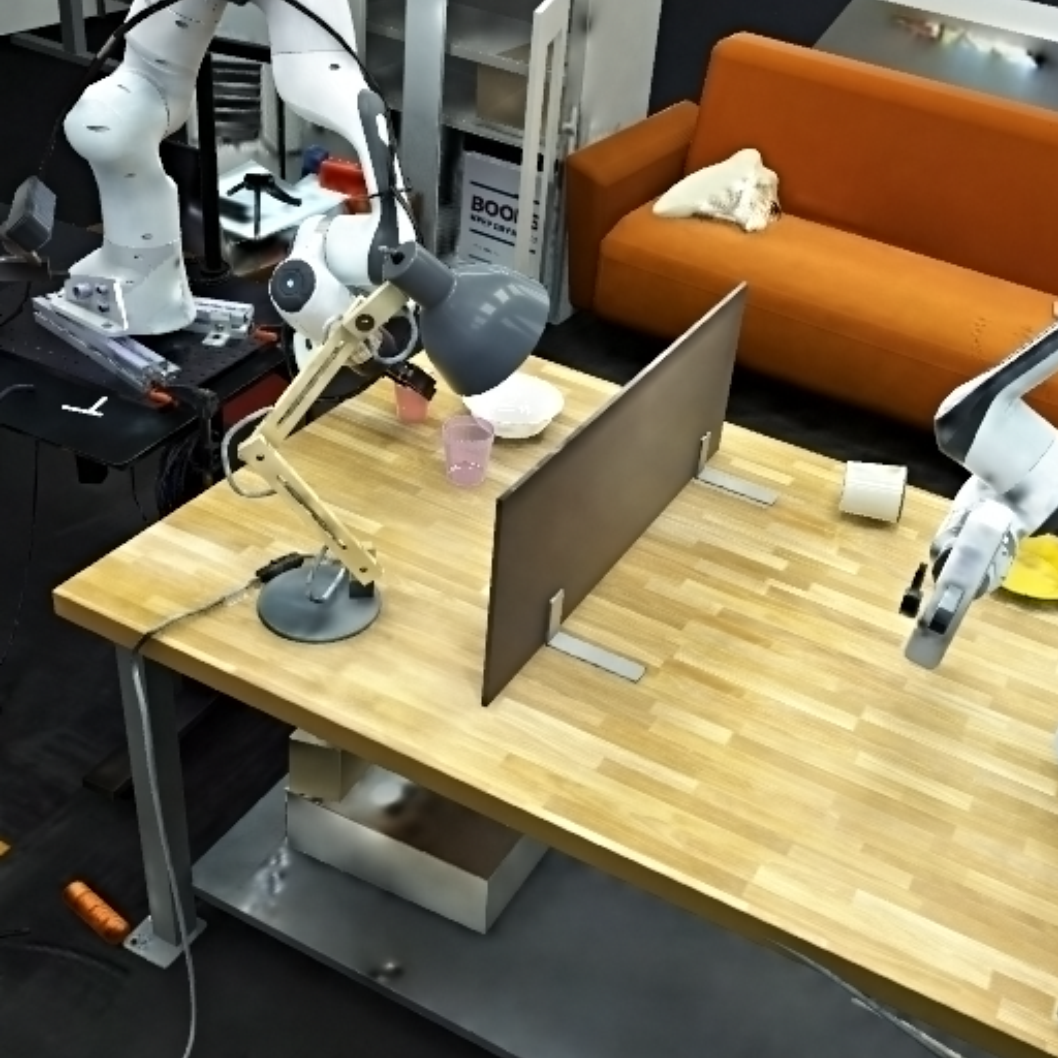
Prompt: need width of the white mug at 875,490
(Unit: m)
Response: 0.1 m.

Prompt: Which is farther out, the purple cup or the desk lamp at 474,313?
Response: The purple cup.

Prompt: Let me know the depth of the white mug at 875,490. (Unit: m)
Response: 1.9 m.

